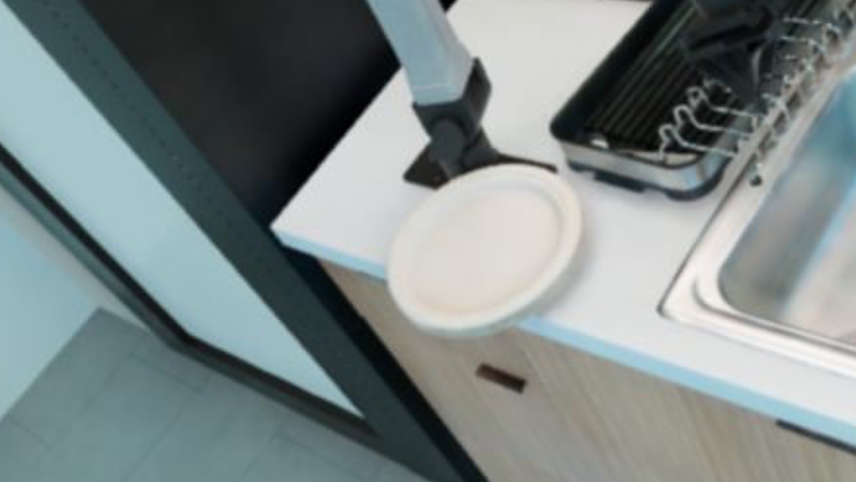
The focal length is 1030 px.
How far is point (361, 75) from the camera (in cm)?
141.9
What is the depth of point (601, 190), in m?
1.116
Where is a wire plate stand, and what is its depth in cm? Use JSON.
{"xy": [771, 98], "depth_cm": 91.3}
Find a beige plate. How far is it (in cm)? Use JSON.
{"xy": [513, 209], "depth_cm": 112.4}
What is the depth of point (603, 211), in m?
1.096
